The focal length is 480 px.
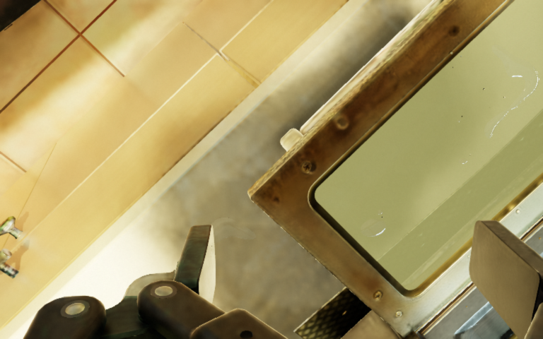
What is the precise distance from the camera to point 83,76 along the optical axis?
1.20 meters

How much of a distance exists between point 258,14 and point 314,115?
0.29m

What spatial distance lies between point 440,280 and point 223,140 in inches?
8.13

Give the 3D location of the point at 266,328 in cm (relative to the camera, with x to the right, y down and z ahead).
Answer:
(-0.1, 3.0, 9.1)

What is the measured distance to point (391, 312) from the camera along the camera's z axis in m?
0.39

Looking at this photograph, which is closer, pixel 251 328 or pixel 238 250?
pixel 251 328

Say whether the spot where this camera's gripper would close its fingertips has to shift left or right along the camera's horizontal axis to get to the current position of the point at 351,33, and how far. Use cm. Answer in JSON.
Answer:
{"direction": "right", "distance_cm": 3.8}

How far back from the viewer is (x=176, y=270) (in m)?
0.13

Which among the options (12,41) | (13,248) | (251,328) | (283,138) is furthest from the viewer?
(12,41)

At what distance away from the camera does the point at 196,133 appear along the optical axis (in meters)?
0.43

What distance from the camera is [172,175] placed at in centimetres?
38.9

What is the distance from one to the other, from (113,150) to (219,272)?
285mm

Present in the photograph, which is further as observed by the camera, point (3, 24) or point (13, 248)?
point (3, 24)

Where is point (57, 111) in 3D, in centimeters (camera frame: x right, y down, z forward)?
(-54.0, -14.7, 121.4)

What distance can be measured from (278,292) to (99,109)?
714 mm

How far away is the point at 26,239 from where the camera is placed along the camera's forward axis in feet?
1.99

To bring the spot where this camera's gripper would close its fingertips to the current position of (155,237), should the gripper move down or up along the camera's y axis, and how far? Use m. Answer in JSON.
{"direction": "down", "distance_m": 0.033}

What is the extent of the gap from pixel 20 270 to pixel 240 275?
259 millimetres

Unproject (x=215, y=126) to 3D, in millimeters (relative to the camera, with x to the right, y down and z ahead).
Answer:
(-47, -37, 408)

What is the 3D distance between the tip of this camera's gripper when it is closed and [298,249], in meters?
0.26

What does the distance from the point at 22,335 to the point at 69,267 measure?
6.2 centimetres

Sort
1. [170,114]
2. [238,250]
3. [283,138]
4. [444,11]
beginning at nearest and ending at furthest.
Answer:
[444,11]
[283,138]
[238,250]
[170,114]

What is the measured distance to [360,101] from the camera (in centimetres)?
31.8

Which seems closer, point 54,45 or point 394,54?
point 394,54

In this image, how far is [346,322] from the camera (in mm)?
469

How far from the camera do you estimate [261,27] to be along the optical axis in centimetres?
53.6

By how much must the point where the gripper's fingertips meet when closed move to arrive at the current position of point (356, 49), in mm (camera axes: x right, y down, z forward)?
(43, -116, 203)
